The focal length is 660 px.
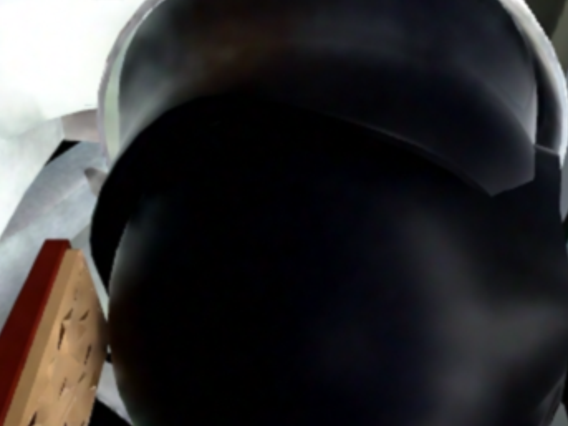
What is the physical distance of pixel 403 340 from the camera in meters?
0.080

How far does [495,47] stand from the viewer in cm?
12.3

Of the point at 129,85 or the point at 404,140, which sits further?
the point at 129,85

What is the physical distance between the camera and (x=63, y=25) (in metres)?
0.183

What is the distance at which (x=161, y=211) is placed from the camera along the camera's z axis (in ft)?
0.317

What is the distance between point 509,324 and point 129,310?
0.172 ft

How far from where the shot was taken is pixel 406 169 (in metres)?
0.087

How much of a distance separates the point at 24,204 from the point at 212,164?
205mm

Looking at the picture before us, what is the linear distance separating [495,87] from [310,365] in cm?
5.9

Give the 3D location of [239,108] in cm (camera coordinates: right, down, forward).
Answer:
(-0.6, -1.5, 9.5)

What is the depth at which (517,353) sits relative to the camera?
0.271 feet

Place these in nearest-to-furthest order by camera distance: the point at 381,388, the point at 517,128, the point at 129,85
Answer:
the point at 381,388
the point at 517,128
the point at 129,85

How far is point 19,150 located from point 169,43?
103mm

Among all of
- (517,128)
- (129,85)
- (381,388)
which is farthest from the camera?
(129,85)

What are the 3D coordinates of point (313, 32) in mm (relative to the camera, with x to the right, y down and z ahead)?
(5, -27, 102)

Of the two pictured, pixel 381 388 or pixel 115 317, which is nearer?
pixel 381 388

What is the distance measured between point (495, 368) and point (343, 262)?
23 millimetres

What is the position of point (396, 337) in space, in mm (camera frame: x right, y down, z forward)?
(14, 15, 80)

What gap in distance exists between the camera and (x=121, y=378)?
0.101 m

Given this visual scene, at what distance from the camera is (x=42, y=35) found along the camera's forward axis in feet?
0.598

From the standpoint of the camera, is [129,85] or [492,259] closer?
[492,259]

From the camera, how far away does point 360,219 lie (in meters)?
0.083

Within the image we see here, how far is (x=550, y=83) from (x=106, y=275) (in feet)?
0.326
